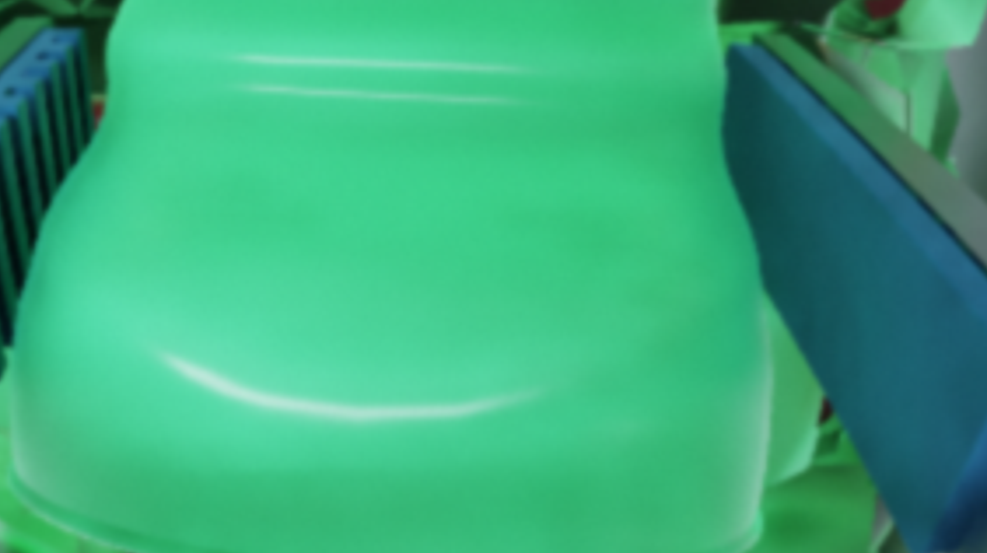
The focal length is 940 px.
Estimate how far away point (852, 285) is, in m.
0.058
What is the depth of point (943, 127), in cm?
17.4
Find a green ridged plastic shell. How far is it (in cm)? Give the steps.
Position in the image: (400, 26)
Endpoints: (105, 64), (724, 83)
Size in pixels = √((724 − 105)² + (83 − 64)²) = 619 px
True size ≈ 5.3 cm
Distance from the camera = focal length × true size / size in pixels = 940 × 5.3 / 619 = 8.0 cm
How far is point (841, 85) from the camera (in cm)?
7.2
